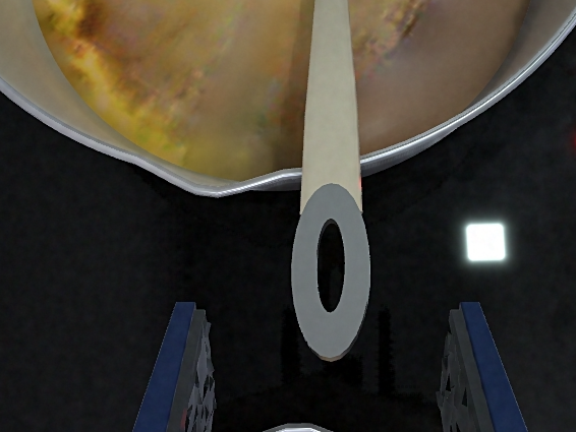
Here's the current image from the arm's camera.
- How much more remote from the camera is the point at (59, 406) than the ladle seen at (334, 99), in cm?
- 6.9 cm.
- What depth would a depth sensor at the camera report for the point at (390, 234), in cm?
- 26.9 cm.
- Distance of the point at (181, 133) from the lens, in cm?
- 26.8 cm.
